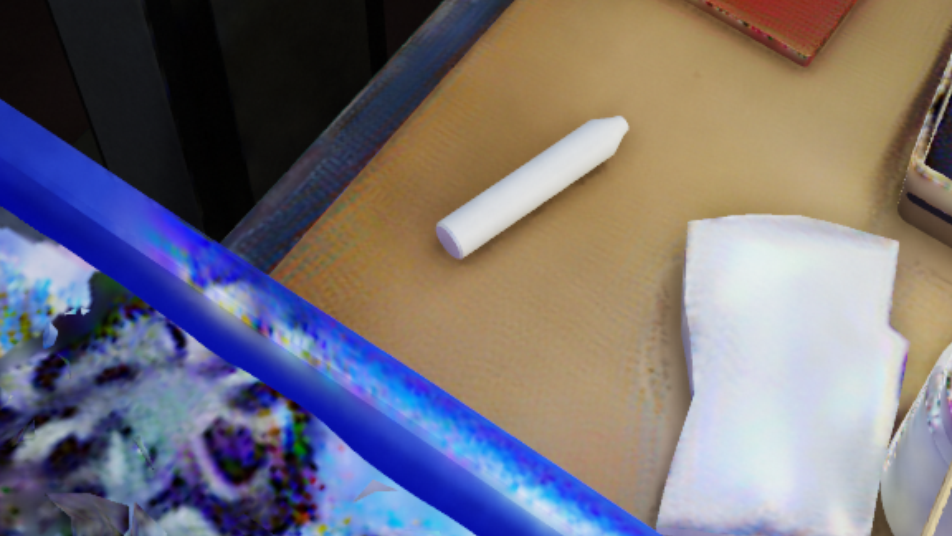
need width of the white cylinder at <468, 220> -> I'd estimate 1.4 cm.
